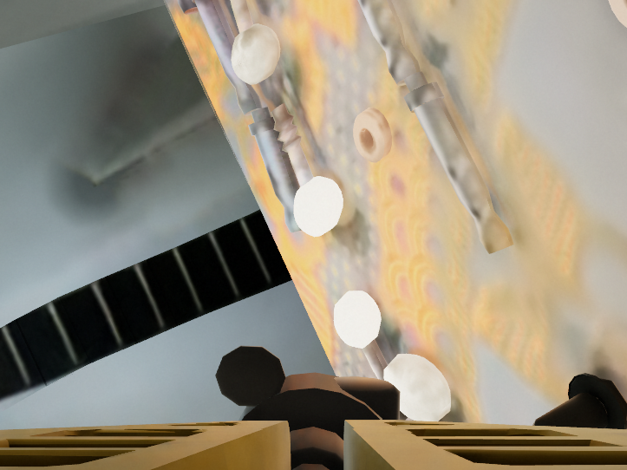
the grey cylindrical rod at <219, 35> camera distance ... 26 centimeters
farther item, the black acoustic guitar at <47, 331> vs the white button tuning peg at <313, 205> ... the black acoustic guitar
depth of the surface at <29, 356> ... 62 centimeters
